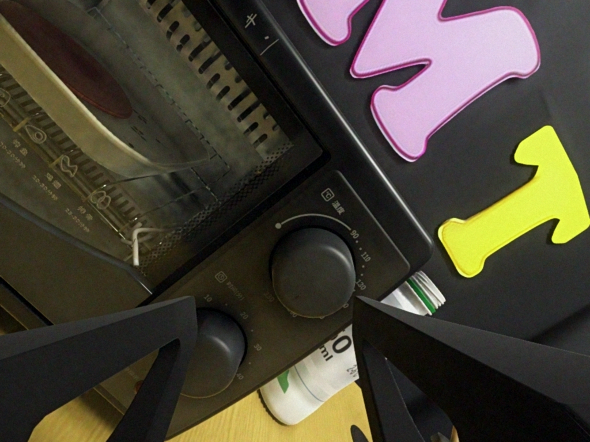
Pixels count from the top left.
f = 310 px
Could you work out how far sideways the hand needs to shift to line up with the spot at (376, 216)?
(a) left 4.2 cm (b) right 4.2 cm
b
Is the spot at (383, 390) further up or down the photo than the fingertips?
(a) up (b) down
b
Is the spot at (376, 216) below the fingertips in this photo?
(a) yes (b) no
b
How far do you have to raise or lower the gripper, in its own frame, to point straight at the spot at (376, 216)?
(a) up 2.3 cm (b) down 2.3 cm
a
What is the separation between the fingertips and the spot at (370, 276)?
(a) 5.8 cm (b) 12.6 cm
a
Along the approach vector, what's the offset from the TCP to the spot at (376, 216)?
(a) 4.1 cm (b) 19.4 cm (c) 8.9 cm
a
